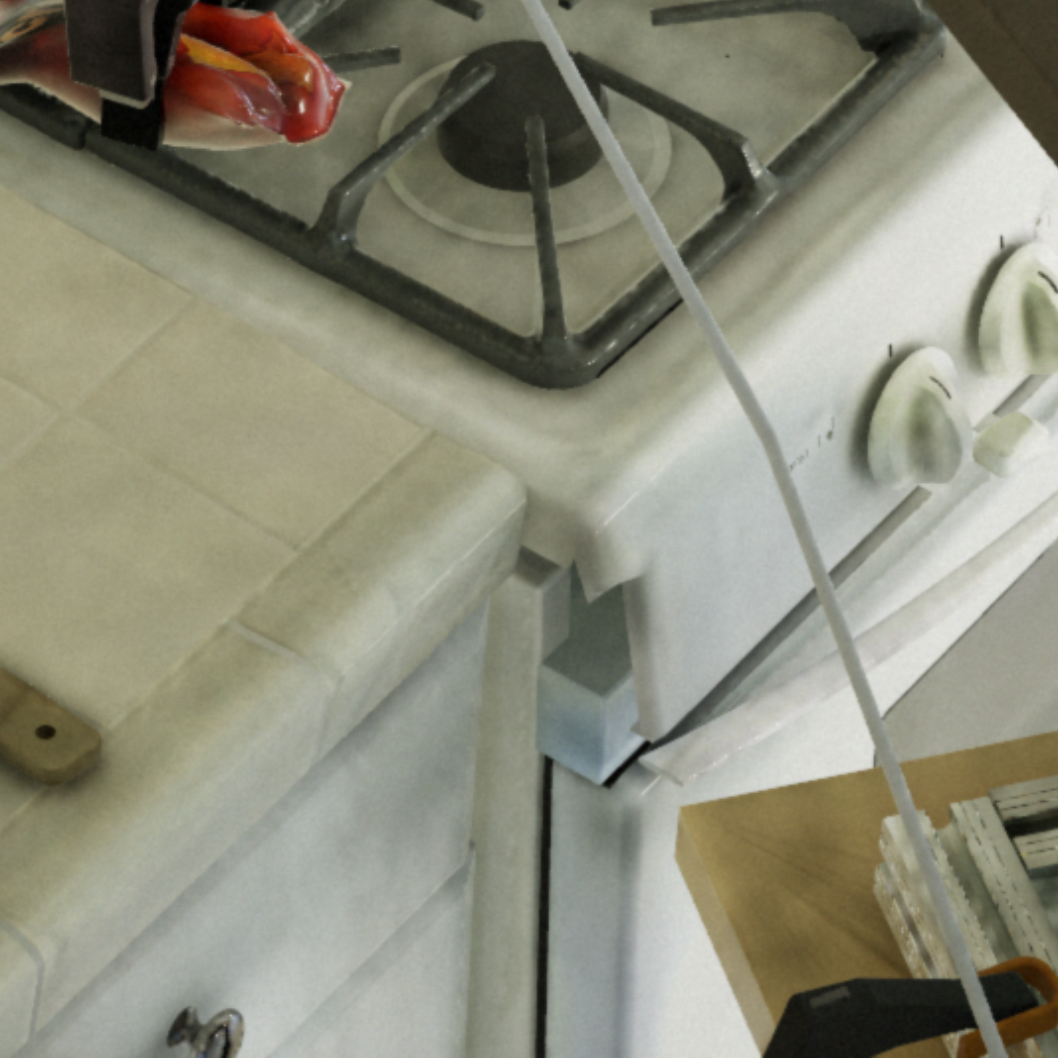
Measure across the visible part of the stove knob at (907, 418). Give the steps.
True size ≈ 3.8 cm
Edges: (869, 423), (966, 411)
Apparent size = √((966 - 869)² + (423 - 411)²) = 98 px
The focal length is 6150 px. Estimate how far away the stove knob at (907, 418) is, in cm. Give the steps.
Depth = focal length × true size / apparent size = 6150 × 3.8 / 98 = 238.5 cm
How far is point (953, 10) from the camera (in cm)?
153.5
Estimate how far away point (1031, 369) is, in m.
2.41
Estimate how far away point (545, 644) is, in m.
2.31
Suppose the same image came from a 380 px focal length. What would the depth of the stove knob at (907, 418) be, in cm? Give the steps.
Depth = focal length × true size / apparent size = 380 × 3.8 / 98 = 14.7 cm
